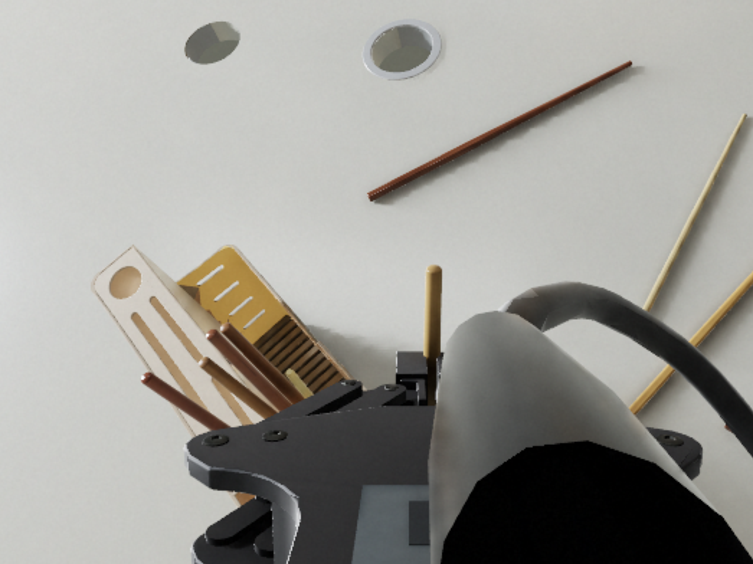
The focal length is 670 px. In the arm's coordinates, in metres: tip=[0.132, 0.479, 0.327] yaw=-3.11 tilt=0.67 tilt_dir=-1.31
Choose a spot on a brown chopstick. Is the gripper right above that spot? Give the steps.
Brown chopstick: pixel (379, 192)
Going straight down, the gripper lands at: (493, 510)
Error right in the picture ~ -0.078 m
Error up in the picture ~ 0.251 m
Picture right, in the arm's axes = (cos(yaw), sin(yaw)) = (cos(-3.11), sin(-3.11)) = (-1.000, -0.032)
Picture up, in the arm's axes = (-sin(yaw), cos(yaw)) = (0.032, -1.000)
Move = error right * picture right + error up * picture up = -0.078 * (-1.000, -0.032) + 0.251 * (0.032, -1.000) = (0.086, -0.249) m
New position = tip + move = (0.132, 0.479) + (0.086, -0.249) = (0.218, 0.230) m
Distance to move = sqrt(0.086**2 + (-0.249)**2) = 0.263 m
Lined up (within 0.02 m)? 0.263 >= 0.02, so no
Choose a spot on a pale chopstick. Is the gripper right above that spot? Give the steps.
Pale chopstick: pixel (700, 200)
Going straight down, the gripper lands at: (493, 510)
Error right in the picture ~ 0.165 m
Error up in the picture ~ 0.215 m
Picture right, in the arm's axes = (cos(yaw), sin(yaw)) = (cos(-3.11), sin(-3.11)) = (-1.000, -0.032)
Picture up, in the arm's axes = (-sin(yaw), cos(yaw)) = (0.032, -1.000)
Move = error right * picture right + error up * picture up = 0.165 * (-1.000, -0.032) + 0.215 * (0.032, -1.000) = (-0.158, -0.220) m
New position = tip + move = (0.132, 0.479) + (-0.158, -0.220) = (-0.026, 0.259) m
Distance to move = sqrt((-0.158)**2 + (-0.220)**2) = 0.271 m
Lined up (within 0.02 m)? 0.271 >= 0.02, so no
